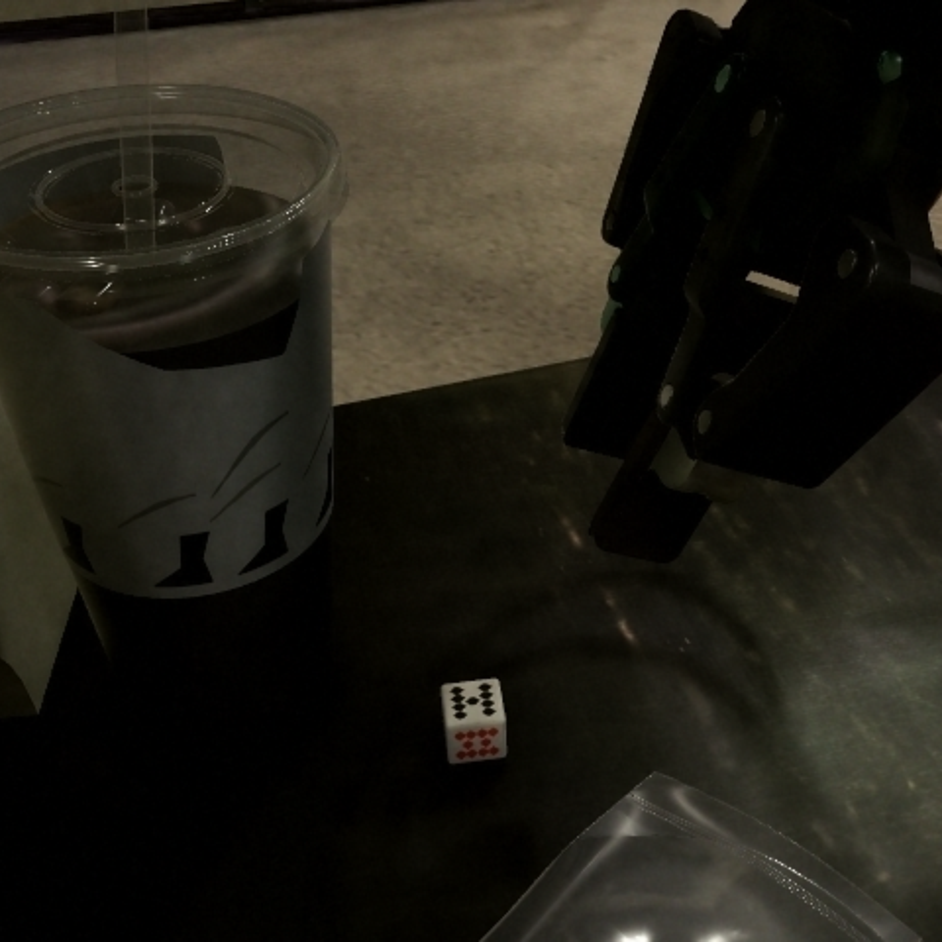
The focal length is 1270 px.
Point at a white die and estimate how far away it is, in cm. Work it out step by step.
Location: (470, 719)
Edges: (469, 681), (479, 761)
Size in pixels = √((479 − 469)² + (761 − 681)²) = 81 px
Real size ≈ 2.1 cm
Depth = focal length × real size / size in pixels = 1270 × 2.1 / 81 = 32.9 cm
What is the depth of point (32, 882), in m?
0.311
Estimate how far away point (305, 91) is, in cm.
174.8
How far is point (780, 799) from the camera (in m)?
0.336
